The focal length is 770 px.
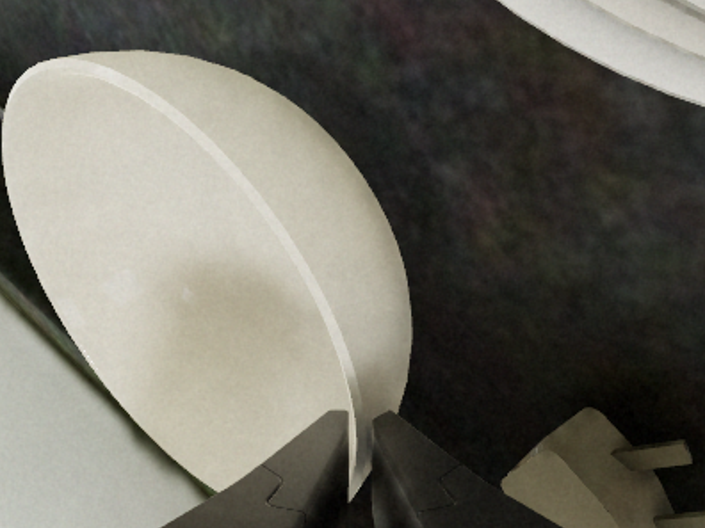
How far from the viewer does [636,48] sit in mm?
107

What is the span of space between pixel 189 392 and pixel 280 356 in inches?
1.12

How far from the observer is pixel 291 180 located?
0.432 feet

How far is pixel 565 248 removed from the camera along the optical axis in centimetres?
19.1

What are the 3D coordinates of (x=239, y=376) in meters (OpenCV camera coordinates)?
(-0.032, 0.032, 0.219)

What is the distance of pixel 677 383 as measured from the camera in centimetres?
19.1

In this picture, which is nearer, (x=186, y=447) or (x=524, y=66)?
(x=524, y=66)

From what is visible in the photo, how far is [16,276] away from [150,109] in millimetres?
166

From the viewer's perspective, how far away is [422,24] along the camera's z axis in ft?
0.602

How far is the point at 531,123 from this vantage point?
178mm

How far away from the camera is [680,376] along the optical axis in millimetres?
189

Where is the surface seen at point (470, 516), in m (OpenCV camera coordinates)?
(0.015, 0.031, 0.096)

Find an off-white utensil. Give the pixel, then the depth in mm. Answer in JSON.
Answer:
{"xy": [230, 249], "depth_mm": 217}

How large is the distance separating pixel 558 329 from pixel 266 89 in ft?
0.347

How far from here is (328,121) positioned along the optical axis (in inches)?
8.78

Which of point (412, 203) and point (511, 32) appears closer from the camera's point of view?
point (511, 32)

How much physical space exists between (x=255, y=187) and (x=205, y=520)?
0.054 meters
